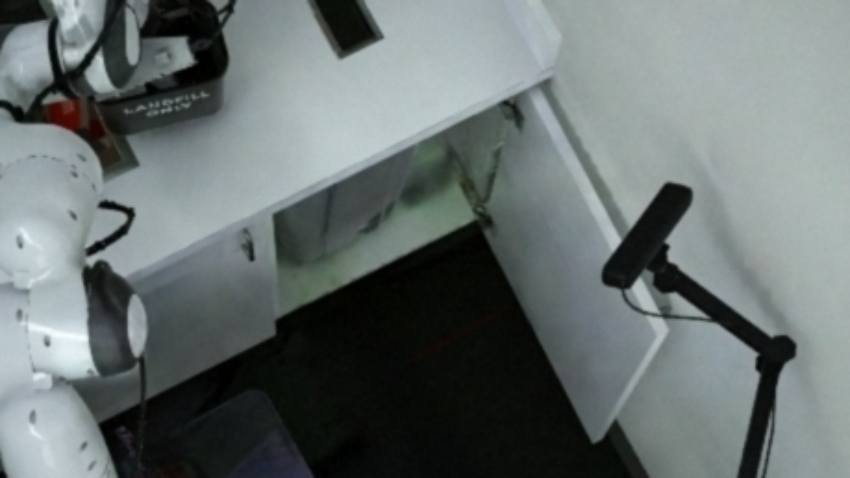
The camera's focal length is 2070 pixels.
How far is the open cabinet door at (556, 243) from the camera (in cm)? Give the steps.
Actual size ≈ 42.8 cm
Endpoints: (503, 141), (633, 390)
Size in the image = √((633 - 503)² + (390 - 141)²) = 281 px
Distance = focal length × actual size / size in the image = 2070 × 42.8 / 281 = 315.3 cm
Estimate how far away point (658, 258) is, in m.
2.392
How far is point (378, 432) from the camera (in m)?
3.566
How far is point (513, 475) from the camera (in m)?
3.559
